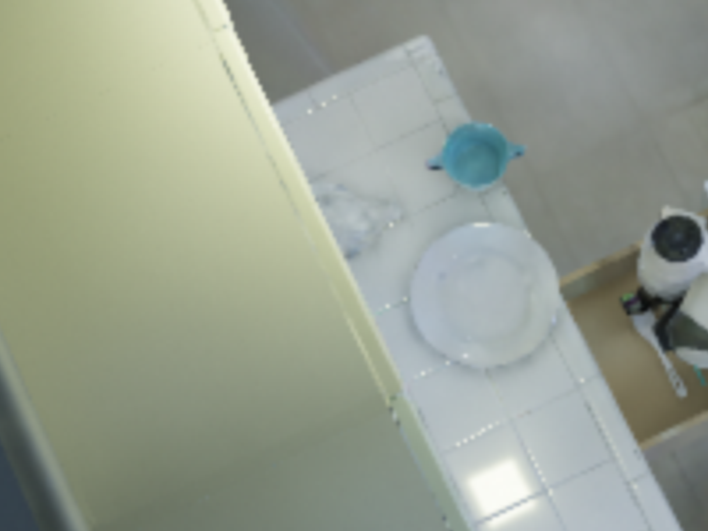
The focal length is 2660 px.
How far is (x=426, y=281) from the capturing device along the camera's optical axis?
12.445 feet

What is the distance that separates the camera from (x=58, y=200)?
242.9 centimetres

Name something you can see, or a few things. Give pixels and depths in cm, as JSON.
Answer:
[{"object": "white plate", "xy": [465, 299], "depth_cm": 379.4}, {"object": "blue two-handled container", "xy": [465, 161], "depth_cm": 385.2}]

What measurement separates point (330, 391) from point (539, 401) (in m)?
1.424

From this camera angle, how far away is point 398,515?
232.6 centimetres

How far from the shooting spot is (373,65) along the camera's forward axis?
3.906 metres

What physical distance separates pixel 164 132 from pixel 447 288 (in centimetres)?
140.4

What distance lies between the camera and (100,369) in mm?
2382

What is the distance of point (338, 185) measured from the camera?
12.597 ft

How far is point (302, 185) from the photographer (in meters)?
2.416

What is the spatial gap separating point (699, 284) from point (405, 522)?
1.379 meters

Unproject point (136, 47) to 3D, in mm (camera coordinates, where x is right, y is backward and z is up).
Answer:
(-202, -2464, 202)

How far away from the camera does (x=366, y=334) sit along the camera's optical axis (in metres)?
2.373

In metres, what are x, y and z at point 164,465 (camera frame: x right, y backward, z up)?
(-0.167, -2.354, -0.177)

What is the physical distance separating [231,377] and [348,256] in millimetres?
1394
